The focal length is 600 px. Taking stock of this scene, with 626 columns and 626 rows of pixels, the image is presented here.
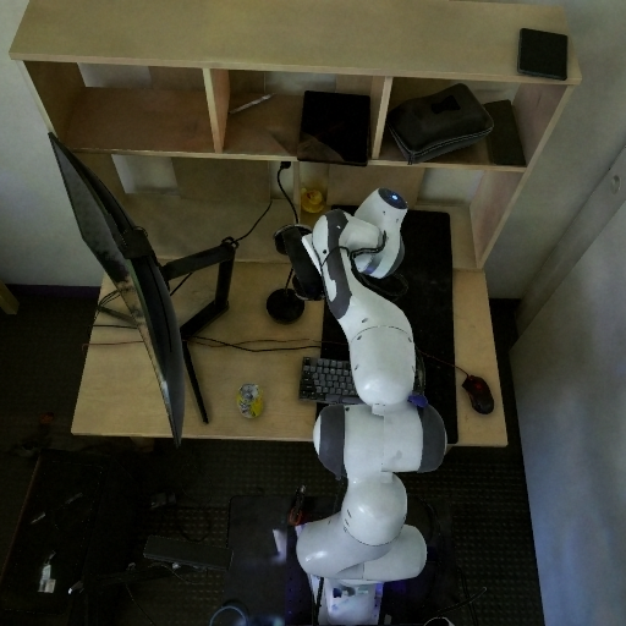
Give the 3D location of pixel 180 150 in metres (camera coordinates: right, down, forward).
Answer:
(-0.336, -0.410, 1.524)

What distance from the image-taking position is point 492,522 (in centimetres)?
232.6

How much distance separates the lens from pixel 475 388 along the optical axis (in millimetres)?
1734

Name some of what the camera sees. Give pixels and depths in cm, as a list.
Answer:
- flat black box (550, 47): 132.7 cm
- black monitor (137, 290): 126.6 cm
- black gooseneck stand (281, 301): 186.3 cm

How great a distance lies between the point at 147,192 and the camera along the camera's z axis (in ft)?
6.84

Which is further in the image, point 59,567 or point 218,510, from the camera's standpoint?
point 218,510

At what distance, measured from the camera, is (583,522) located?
190.0 centimetres

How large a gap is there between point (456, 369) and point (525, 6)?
97.0 cm

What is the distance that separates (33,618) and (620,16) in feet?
7.33

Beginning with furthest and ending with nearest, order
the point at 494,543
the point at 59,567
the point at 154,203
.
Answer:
the point at 494,543, the point at 154,203, the point at 59,567

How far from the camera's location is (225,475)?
7.806 ft

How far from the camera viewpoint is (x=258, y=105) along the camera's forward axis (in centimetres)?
161.0

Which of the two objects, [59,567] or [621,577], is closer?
[621,577]

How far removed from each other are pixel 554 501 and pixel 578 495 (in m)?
0.20

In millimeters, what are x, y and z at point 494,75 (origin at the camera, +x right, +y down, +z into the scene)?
(390, -510, 1292)

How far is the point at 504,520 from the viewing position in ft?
7.65

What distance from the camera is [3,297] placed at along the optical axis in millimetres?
2552

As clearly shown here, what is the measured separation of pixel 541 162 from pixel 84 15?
1378 mm
